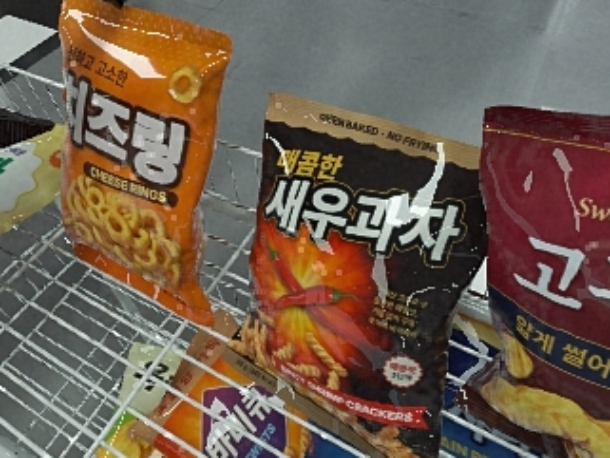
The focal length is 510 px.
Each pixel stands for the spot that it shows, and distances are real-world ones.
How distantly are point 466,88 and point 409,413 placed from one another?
5.803 ft

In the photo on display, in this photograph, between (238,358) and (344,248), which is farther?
(238,358)

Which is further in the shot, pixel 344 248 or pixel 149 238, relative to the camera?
pixel 149 238

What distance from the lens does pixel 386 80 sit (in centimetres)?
192.6

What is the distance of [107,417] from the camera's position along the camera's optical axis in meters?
1.303

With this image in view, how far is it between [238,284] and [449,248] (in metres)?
1.223

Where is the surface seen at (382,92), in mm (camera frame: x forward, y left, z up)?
(1889, -301, 534)

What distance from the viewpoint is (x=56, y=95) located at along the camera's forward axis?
80.44 inches

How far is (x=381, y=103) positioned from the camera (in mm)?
1853

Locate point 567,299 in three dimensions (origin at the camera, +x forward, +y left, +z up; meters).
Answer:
(0.239, -0.119, -0.029)

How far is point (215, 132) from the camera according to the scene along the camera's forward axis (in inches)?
13.24

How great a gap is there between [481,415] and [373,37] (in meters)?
1.996

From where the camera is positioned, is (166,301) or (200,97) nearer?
(200,97)

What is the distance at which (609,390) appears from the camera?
9.90 inches

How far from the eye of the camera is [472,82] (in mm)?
1878

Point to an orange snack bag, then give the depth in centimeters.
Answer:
[141,181], 35.1 centimeters

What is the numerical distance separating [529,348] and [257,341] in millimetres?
179

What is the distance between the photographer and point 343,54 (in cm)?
205.0
